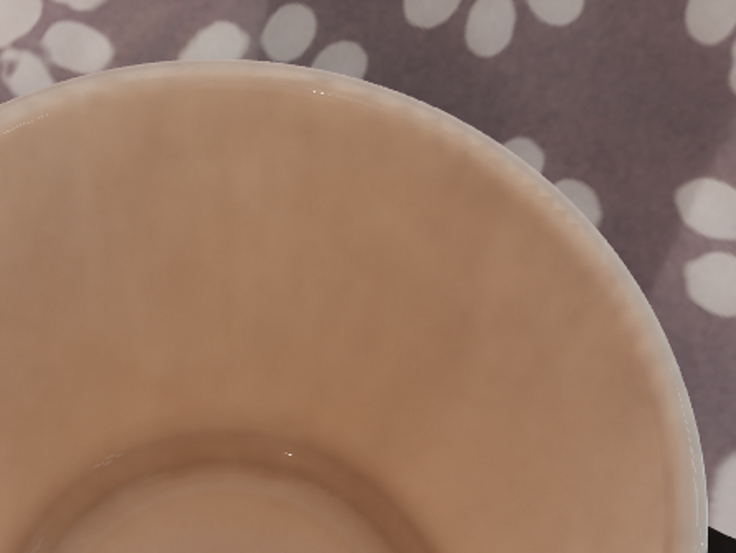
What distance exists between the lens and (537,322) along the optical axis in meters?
0.123

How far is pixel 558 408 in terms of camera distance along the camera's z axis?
0.124m

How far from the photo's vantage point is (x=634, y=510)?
0.352ft

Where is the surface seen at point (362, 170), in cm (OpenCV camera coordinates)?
(-0.1, -1.1, 12.7)

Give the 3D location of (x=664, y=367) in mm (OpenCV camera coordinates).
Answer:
(24, 8, 106)

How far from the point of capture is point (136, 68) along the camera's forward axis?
119 mm

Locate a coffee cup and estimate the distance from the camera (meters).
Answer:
(99, 515), 0.170 meters

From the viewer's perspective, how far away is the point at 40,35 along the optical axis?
0.214 meters

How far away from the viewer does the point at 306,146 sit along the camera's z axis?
0.414 feet

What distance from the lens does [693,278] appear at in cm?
21.7

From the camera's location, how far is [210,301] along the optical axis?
0.149 metres

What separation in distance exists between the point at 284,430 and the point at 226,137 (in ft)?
0.193
